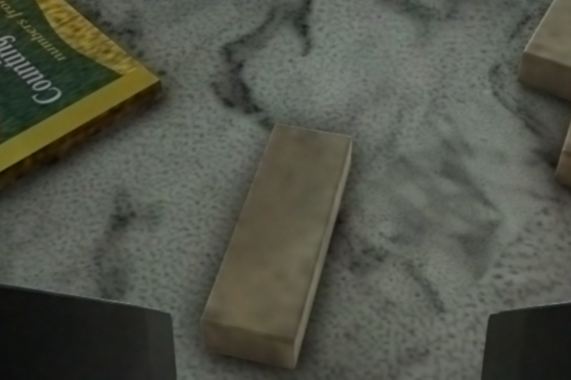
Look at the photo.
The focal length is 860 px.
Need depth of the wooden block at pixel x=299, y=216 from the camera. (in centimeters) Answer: 24.6
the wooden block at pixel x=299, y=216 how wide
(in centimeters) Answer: 2.7
